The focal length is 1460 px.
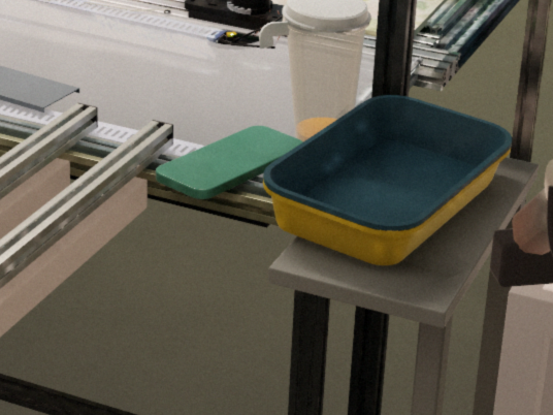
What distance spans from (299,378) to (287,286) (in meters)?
0.28

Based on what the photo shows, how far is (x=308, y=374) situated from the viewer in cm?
185.0

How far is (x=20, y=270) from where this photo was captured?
157.6cm

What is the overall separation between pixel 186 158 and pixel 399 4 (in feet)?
1.10

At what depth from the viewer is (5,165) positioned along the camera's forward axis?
1751 mm

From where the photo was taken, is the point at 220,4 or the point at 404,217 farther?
the point at 220,4

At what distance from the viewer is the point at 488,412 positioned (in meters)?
2.02

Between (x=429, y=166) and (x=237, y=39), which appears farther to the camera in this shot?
(x=237, y=39)

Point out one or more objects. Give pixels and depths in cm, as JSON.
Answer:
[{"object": "blue tub", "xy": [356, 165], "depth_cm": 181.2}, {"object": "green lid", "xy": [196, 174], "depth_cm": 176.3}, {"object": "yellow tub", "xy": [324, 230], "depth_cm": 163.0}]

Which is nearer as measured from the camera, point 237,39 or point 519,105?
point 237,39

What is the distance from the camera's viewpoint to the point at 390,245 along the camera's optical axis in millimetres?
1598

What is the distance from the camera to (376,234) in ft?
5.21

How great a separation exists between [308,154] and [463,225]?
0.20 meters

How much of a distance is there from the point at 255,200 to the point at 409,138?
9.36 inches

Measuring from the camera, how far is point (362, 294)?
157.6 cm

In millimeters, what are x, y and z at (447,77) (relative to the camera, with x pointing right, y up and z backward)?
(253, 192, -2160)

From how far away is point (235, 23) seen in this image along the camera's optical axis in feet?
7.38

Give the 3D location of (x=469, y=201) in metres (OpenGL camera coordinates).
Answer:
(0.234, 0.007, -1.769)
